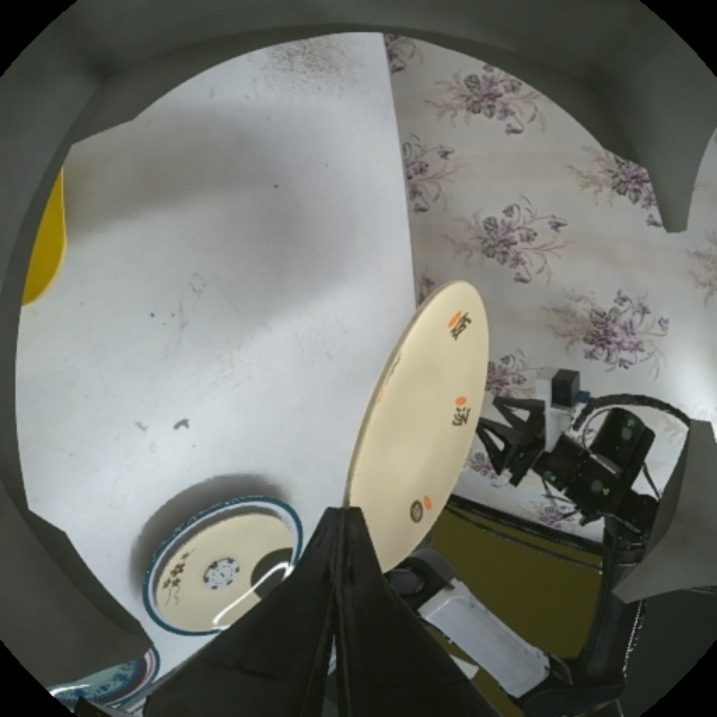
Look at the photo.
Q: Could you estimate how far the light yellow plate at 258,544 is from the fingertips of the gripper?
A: 227 millimetres.
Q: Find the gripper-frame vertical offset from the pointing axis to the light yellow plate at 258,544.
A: Down: 181 millimetres.
